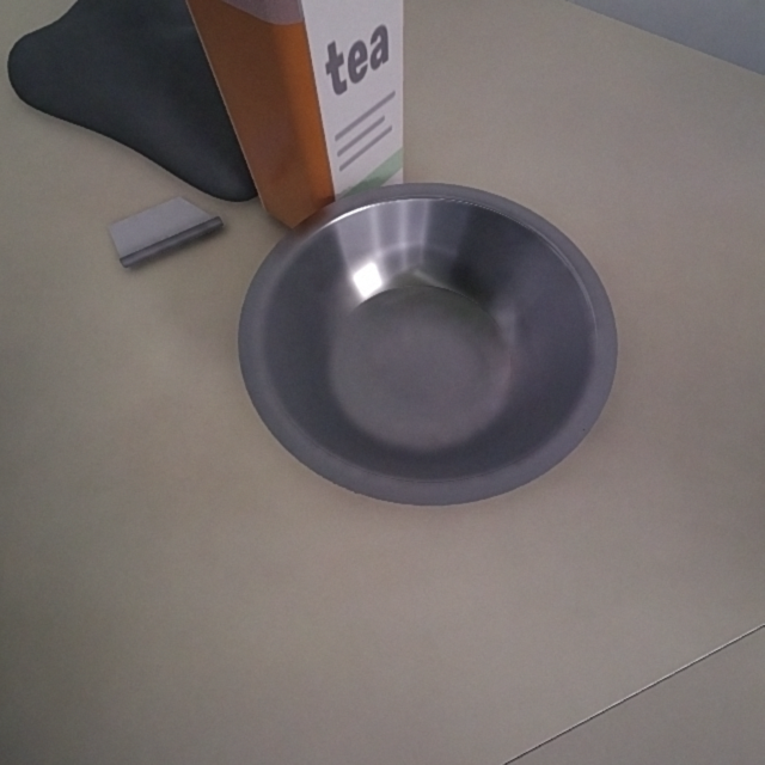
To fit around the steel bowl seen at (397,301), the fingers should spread 7 inches.
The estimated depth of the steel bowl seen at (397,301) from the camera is 10 inches.
